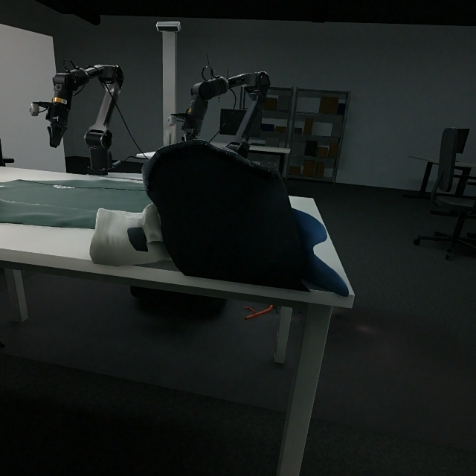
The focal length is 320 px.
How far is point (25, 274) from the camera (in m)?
2.01
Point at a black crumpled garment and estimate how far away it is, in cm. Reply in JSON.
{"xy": [253, 220], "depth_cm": 48.6}
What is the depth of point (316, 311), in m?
0.57
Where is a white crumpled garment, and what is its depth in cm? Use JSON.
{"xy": [115, 253], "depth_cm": 53.8}
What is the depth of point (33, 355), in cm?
134.5
